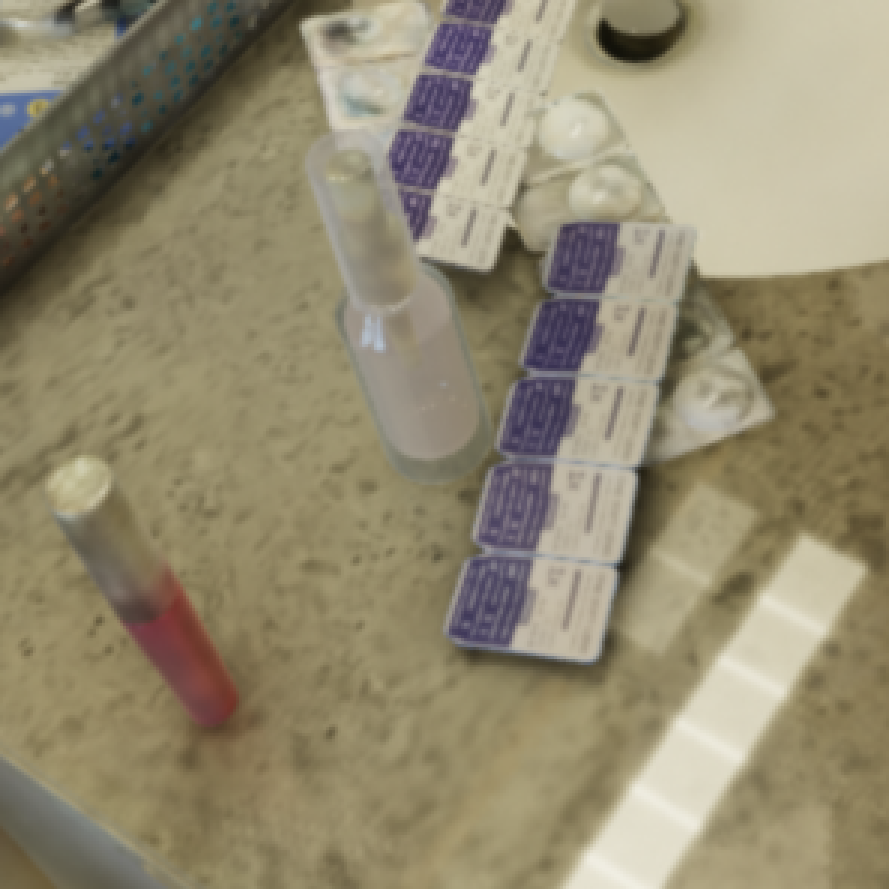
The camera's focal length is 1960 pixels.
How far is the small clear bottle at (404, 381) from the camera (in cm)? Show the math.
Actual span ≈ 3.2 cm
Opposite edges: (362, 394), (472, 361)
Span in pixels = √((472 − 362)² + (394 − 361)²) = 115 px
Distance from the camera = focal length × actual span ÷ span in pixels = 1960 × 3.2 ÷ 115 = 54.5 cm
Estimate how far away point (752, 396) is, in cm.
58.5
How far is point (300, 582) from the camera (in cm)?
56.6
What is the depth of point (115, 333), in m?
0.634
